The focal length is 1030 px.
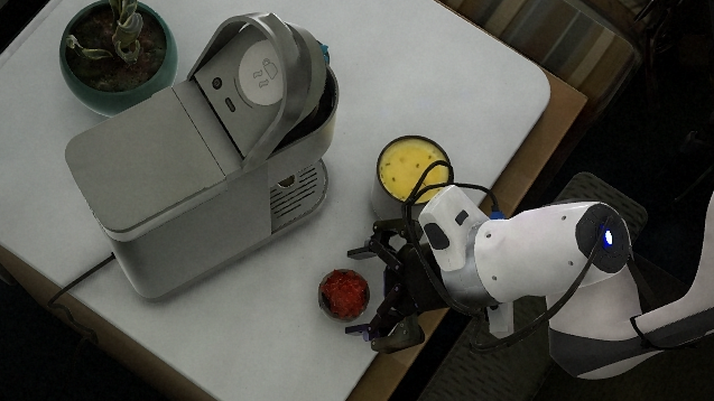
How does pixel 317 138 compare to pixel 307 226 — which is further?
pixel 307 226

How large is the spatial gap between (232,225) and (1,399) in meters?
0.934

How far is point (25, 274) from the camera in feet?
4.923

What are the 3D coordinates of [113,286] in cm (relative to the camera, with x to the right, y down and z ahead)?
(-29.3, 10.3, 123.5)

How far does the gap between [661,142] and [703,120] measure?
107mm

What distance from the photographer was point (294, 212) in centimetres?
125.1

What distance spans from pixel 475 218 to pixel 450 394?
0.968ft

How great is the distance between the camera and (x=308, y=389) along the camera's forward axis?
1211 millimetres

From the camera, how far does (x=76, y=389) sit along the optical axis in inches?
73.11

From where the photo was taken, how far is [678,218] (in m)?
2.051

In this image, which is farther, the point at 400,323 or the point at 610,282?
the point at 400,323

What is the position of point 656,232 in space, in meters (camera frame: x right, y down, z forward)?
(0.595, 0.063, 2.038)

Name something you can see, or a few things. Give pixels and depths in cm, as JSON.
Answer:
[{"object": "grey machine", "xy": [169, 220], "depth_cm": 100.2}, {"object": "red succulent", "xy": [345, 287], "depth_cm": 118.2}, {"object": "snake plant", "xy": [122, 47], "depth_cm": 119.7}]

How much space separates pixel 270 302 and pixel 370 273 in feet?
0.418

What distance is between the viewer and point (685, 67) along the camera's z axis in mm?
2054

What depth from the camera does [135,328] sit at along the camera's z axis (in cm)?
122.0

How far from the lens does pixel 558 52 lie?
1.445m

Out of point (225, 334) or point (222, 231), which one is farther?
point (225, 334)
